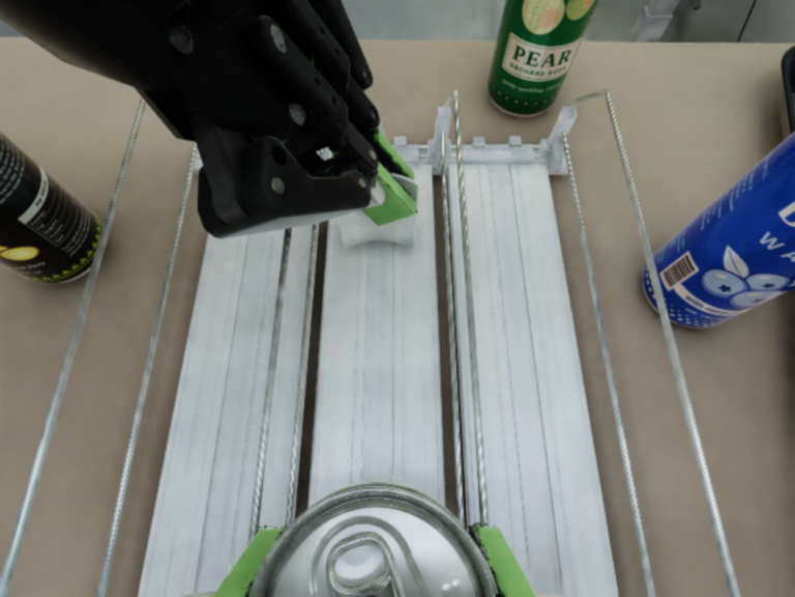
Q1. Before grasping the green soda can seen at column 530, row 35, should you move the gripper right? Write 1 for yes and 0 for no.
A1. 1

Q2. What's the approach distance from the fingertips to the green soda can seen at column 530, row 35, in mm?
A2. 111 mm

